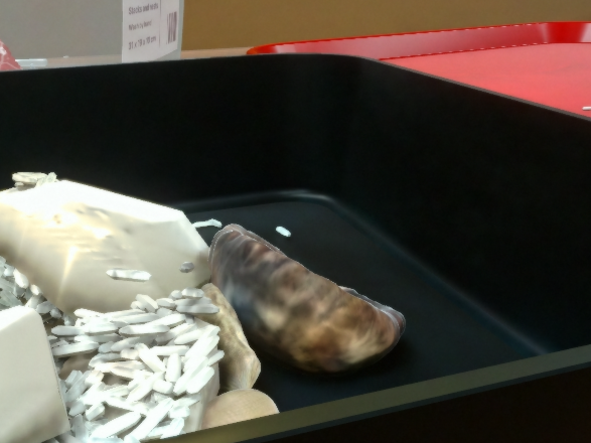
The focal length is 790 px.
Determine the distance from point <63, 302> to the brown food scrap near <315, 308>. about 4.6 centimeters
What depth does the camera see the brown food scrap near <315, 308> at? about 13.0 centimeters
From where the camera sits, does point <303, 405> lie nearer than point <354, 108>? yes
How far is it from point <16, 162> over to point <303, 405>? about 12.2 centimeters
